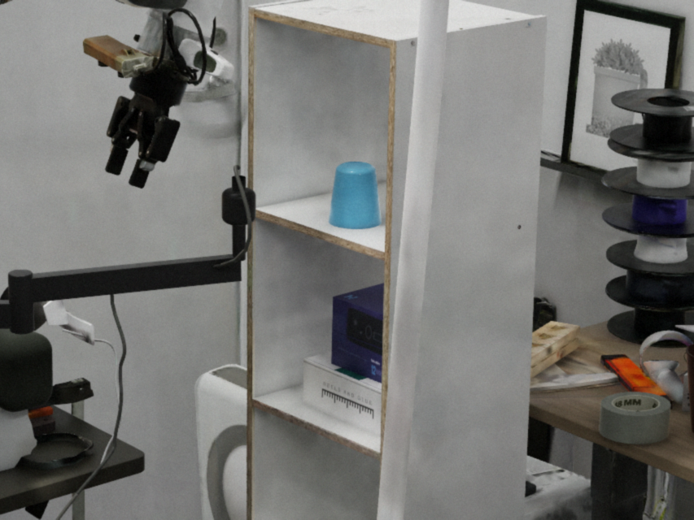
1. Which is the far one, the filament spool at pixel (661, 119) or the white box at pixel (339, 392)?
the filament spool
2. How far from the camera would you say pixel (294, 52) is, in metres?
3.17 m
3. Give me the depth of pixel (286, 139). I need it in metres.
3.20 m
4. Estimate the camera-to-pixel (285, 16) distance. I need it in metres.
3.05 m
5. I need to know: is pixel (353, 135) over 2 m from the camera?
yep
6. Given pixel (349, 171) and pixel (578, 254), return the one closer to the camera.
pixel (349, 171)
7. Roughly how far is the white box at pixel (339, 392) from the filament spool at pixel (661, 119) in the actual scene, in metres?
0.90 m
